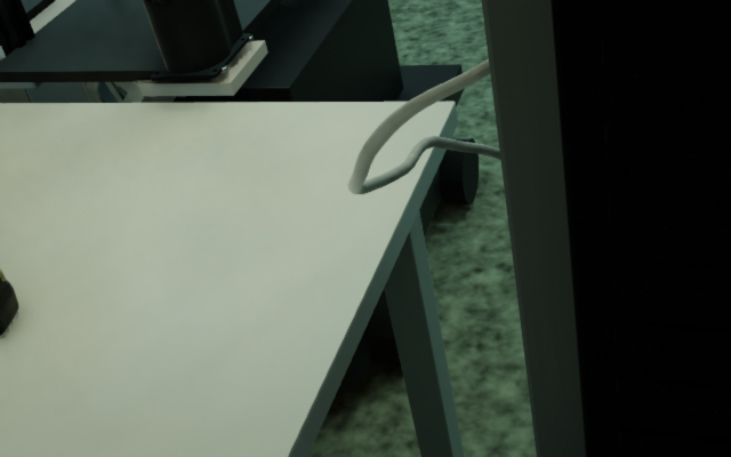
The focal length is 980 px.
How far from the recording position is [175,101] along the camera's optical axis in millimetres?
1601

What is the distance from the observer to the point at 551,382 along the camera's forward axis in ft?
1.372

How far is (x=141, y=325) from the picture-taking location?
0.746 metres

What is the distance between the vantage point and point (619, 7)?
0.996 feet

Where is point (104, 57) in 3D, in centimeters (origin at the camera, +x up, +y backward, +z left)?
(19.2, -110.7, 29.4)

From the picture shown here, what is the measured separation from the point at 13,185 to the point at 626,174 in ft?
2.489

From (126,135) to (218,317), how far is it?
339mm

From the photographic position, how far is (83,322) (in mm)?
761

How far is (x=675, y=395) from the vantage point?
1.277 ft

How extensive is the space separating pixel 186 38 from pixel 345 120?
19.8 cm

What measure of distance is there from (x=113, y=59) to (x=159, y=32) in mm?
110

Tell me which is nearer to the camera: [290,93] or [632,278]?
[632,278]

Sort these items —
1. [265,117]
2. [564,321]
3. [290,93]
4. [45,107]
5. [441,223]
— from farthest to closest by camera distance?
[441,223] > [290,93] > [45,107] > [265,117] > [564,321]

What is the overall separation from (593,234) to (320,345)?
35.9cm

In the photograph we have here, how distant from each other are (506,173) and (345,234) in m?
0.438

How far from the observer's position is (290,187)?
86.5 cm

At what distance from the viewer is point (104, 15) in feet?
3.984

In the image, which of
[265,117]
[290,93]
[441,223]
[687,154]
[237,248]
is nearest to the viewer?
[687,154]

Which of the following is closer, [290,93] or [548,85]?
[548,85]

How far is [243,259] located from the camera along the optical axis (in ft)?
2.591

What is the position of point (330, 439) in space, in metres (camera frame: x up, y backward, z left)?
(-0.350, -1.632, 0.058)

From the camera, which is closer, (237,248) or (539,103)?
(539,103)

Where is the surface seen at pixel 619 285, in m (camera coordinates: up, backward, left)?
(-0.021, -0.364, -0.094)
